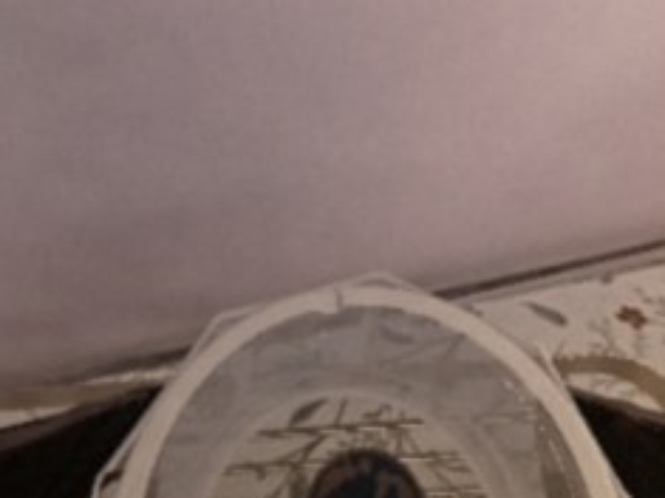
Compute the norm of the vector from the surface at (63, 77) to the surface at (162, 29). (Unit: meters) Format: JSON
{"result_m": 0.045}
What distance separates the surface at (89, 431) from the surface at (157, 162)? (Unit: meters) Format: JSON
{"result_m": 0.197}
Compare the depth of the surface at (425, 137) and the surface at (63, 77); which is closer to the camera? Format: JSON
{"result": "surface at (63, 77)"}
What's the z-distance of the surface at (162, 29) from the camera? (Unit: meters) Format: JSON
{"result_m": 0.197}
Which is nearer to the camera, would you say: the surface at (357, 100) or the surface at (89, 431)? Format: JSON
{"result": "surface at (89, 431)"}
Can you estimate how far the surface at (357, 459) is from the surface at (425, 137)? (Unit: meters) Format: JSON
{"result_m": 0.236}
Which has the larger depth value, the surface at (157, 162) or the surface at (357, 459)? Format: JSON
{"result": "surface at (157, 162)"}
